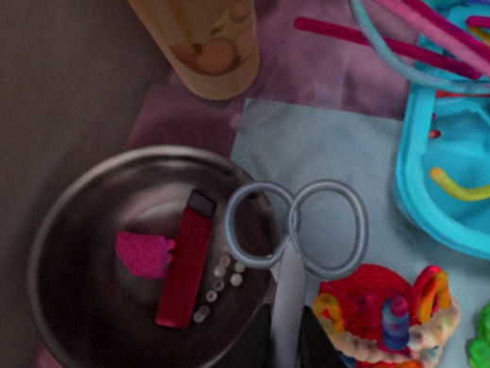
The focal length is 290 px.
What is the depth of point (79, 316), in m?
0.17
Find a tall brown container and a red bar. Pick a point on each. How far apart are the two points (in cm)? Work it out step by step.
Tall brown container: at (213, 62), depth ≈ 19.1 cm
Red bar: at (174, 310), depth ≈ 19.2 cm
Gap in the image plane ≈ 16.6 cm
Depth gap = 19.2 − 19.1 = 0.1 cm
Straight-line distance = √(gap in the image plane² + depth gap²) = √(16.6² + 0.1²) = 16.6 cm
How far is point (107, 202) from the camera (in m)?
0.20
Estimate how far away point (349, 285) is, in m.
0.18
